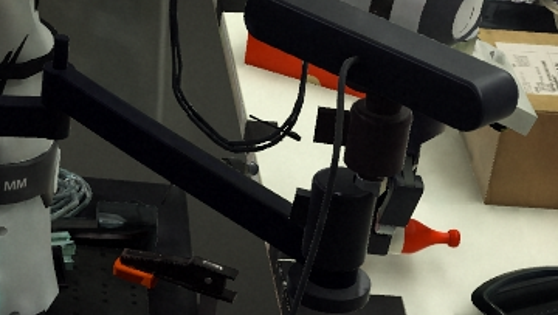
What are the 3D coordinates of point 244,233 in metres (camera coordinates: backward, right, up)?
(-3.626, -0.058, -0.127)

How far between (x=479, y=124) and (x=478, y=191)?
1.01 meters

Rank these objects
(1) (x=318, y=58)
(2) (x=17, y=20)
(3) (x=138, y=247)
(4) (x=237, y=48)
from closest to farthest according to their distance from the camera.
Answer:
(1) (x=318, y=58), (2) (x=17, y=20), (3) (x=138, y=247), (4) (x=237, y=48)

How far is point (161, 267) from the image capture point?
1900 mm

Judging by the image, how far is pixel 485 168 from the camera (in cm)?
215.9

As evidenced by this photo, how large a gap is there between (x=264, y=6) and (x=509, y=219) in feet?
3.04

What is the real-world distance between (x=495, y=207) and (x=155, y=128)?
0.82 m

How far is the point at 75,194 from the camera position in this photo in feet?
6.54

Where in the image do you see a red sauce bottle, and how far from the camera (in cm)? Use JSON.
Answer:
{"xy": [416, 242], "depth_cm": 199.7}

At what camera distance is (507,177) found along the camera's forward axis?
213.9 cm

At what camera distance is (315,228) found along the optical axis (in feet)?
4.15

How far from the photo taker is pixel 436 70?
1180 mm

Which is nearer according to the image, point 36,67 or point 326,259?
point 326,259

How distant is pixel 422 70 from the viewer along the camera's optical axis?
1.19 metres

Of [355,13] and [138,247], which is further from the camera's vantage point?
[138,247]

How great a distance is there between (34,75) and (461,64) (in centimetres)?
54.9

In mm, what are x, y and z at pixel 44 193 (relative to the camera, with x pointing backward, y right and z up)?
(-1722, -186, -28)

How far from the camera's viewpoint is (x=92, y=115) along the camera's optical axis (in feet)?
4.66
